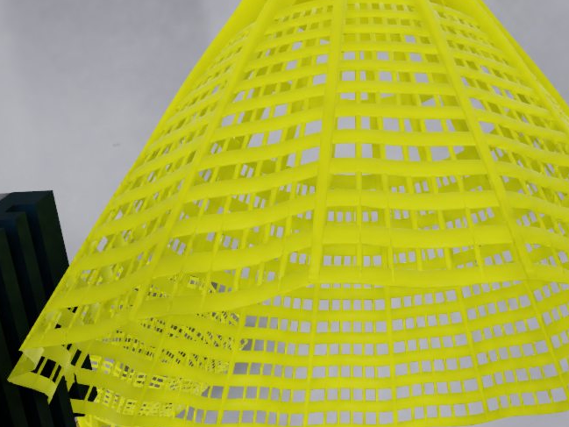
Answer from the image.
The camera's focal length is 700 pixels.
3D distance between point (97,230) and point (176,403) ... 38 mm.
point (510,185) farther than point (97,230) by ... 30 mm.
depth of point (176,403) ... 89 mm.
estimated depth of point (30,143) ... 278 mm.
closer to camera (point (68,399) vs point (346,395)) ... Point (68,399).
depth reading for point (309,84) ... 56 mm.
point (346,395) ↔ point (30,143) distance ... 152 mm.
